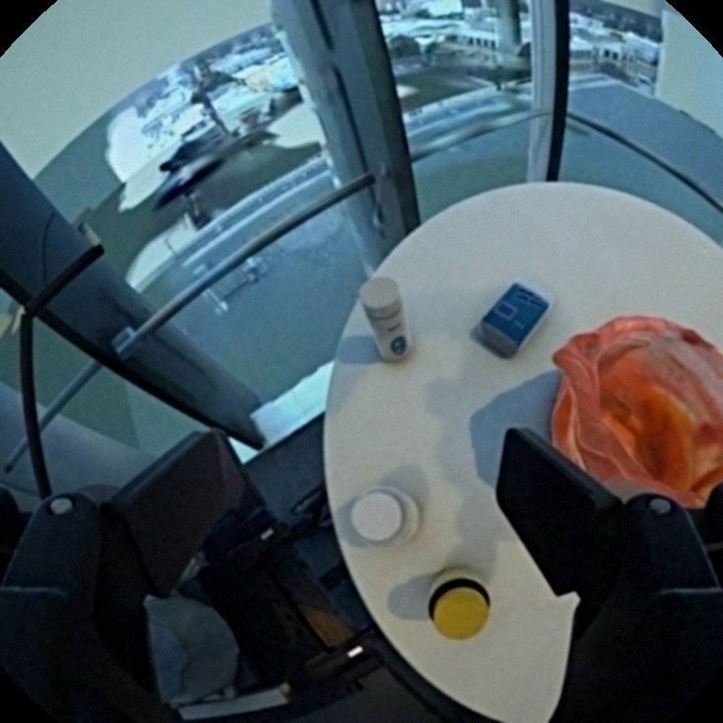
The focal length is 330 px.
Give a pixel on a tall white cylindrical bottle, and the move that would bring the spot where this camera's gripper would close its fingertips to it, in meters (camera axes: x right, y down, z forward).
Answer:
(389,327), offset (0.029, -0.062, 0.257)

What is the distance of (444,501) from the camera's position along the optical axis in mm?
317

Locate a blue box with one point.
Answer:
[523,313]

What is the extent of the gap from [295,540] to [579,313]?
0.515 meters

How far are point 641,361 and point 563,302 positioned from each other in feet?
0.461

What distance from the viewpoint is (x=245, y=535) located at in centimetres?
37.4

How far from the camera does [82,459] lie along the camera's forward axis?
1.228m

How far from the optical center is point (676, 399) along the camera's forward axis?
0.800 feet

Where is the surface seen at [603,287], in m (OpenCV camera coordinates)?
(0.363, -0.111, 0.384)

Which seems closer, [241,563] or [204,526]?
[204,526]

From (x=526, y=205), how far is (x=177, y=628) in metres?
0.829

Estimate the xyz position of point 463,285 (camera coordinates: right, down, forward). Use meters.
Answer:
(0.146, -0.109, 0.442)

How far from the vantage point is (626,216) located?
437mm

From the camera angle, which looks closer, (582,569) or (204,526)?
(582,569)

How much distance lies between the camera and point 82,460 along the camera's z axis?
122.4cm

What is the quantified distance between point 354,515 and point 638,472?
0.219 meters

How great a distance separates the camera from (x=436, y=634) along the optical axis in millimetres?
247

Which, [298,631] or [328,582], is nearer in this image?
[298,631]

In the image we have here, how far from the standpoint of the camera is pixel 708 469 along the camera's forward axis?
0.176m
